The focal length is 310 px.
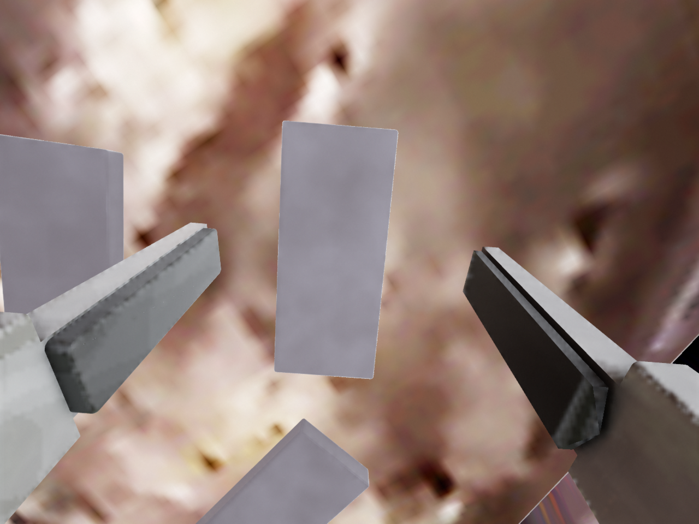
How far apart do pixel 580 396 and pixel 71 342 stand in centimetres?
6.5

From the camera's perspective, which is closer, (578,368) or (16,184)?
(578,368)

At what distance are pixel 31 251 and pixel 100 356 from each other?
10.3 centimetres

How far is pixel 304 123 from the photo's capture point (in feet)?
0.33

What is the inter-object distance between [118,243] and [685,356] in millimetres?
222

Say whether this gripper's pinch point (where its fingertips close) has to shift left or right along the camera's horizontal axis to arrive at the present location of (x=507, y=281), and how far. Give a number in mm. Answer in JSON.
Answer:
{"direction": "right", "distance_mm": 34}

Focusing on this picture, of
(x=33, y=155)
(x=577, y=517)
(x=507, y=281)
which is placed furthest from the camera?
(x=577, y=517)

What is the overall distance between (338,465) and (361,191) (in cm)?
10.8

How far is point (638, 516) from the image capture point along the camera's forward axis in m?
0.04

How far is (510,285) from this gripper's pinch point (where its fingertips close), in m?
0.04

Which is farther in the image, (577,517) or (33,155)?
(577,517)

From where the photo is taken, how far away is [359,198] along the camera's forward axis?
0.346 ft

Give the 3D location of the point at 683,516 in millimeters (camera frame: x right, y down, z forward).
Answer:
(33, 25, 31)

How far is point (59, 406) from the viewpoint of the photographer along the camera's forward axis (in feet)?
0.14

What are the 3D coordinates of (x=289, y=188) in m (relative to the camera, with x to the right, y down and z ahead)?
(-0.020, -0.025, 0.105)

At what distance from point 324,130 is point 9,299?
0.421 ft

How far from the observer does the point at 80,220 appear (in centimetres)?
10.7

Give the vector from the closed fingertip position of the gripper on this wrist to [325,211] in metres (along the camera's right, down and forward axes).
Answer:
(-0.007, -0.017, 0.025)

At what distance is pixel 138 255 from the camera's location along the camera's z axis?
61 millimetres

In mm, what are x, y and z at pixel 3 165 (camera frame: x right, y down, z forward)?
(-115, -32, 104)

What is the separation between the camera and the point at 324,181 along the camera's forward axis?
0.10 metres

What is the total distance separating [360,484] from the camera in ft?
0.42

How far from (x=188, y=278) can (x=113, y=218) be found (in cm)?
6.9

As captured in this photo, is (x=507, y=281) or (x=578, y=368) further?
(x=507, y=281)

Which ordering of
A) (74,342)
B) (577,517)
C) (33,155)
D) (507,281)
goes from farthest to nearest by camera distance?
(577,517) > (33,155) > (507,281) > (74,342)

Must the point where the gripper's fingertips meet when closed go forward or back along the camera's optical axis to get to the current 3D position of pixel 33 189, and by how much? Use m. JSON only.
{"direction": "forward", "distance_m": 0.023}

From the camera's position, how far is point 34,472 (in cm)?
3.8
